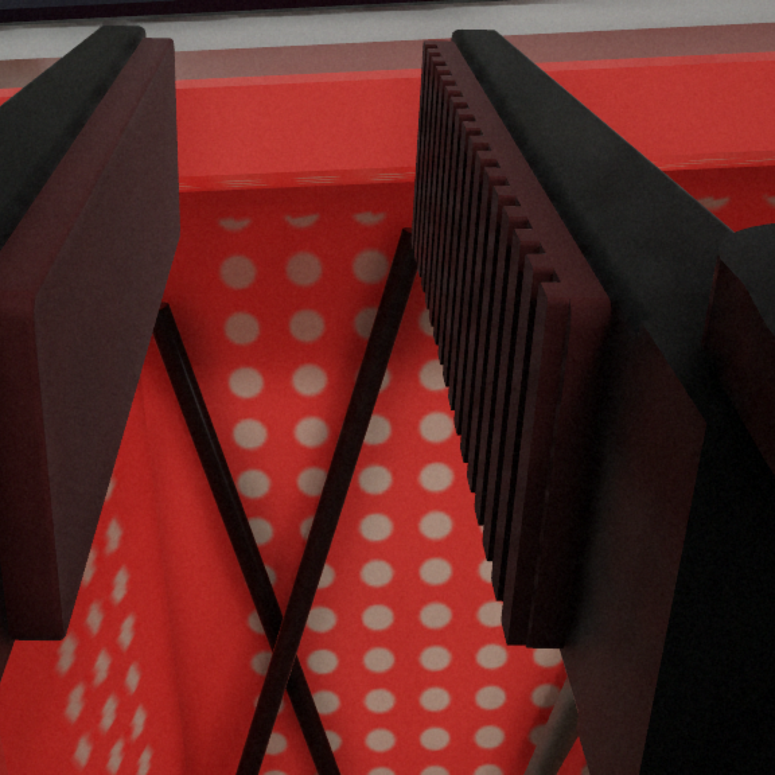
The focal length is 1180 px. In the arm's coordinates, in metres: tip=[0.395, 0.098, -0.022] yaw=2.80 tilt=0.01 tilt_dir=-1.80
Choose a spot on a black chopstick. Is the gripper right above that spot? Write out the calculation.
Black chopstick: pixel (238, 530)
Going straight down, the gripper lands at: (300, 32)
Error right in the image ≈ -0.011 m
Error up in the image ≈ -0.112 m
Image right, in the arm's axes = (cos(yaw), sin(yaw)) = (cos(2.80), sin(2.80)) = (-0.942, 0.335)
Image up, in the arm's axes = (-sin(yaw), cos(yaw)) = (-0.335, -0.942)
Move = error right * image right + error up * image up = -0.011 * (-0.942, 0.335) + (-0.112) * (-0.335, -0.942) = (0.048, 0.102) m
Goal = tip + move = (0.395, 0.098) + (0.048, 0.102) = (0.443, 0.200) m
Length of the move = sqrt(0.048^2 + 0.102^2) = 0.113 m
Lined up (within 0.02 m)? 0.113 >= 0.02, so no
